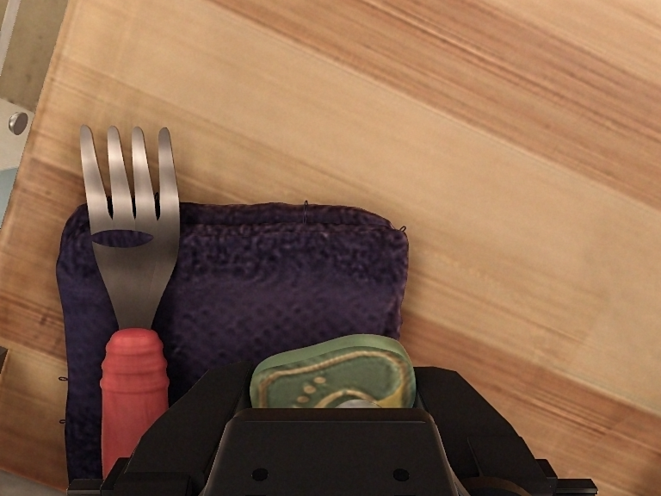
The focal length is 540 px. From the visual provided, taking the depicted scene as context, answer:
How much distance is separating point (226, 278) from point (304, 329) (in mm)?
27

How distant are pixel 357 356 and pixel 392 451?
5.9 centimetres

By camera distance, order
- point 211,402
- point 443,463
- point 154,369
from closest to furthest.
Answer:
point 443,463 < point 211,402 < point 154,369

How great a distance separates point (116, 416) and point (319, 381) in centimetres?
6.4

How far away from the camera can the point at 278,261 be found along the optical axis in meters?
0.15

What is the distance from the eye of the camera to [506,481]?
0.09 metres

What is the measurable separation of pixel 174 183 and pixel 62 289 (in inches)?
1.81

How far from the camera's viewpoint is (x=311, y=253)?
152 millimetres

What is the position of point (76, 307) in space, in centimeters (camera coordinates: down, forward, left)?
(1.7, 15.6, 7.3)

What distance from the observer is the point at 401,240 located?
0.496ft

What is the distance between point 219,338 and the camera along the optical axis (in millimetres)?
159

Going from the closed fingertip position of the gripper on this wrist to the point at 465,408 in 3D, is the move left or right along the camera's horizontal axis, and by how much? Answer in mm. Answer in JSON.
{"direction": "right", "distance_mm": 28}

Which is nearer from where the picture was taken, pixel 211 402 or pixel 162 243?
pixel 211 402

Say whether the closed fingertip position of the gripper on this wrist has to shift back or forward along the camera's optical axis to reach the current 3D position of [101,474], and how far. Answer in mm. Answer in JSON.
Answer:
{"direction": "forward", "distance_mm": 27}

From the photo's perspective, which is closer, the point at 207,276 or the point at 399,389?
the point at 399,389

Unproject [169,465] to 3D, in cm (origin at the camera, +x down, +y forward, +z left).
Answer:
(3.8, 9.5, 2.8)

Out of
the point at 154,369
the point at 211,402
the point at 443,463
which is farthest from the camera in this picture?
the point at 154,369

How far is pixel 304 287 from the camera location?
0.15 meters

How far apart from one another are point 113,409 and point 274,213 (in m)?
0.07

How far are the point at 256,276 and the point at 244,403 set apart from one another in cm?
3.9

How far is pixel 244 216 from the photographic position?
155 millimetres

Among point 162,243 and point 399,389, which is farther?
point 162,243

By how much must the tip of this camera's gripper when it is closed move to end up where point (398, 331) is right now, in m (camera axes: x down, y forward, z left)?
(-0.015, 0.017, -0.020)

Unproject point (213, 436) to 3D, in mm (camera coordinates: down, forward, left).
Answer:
(36, 103, 22)

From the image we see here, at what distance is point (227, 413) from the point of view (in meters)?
0.11

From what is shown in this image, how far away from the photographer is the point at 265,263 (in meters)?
0.15

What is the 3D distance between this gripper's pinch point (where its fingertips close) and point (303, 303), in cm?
2.9
